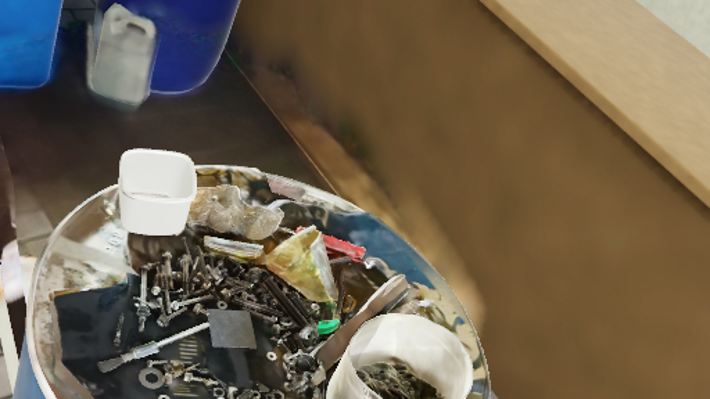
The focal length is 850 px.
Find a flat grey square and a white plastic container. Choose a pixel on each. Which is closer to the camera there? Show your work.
Flat grey square: at (223, 323), depth ≈ 105.4 cm
White plastic container: at (142, 186), depth ≈ 117.3 cm
Depths: 105.4 < 117.3
Answer: flat grey square
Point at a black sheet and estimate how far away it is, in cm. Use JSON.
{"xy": [82, 337], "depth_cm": 95.8}
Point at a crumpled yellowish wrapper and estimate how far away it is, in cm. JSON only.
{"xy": [301, 251], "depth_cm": 117.8}
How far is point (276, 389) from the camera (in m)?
1.01
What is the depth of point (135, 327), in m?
1.00
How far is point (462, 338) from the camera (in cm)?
117.0
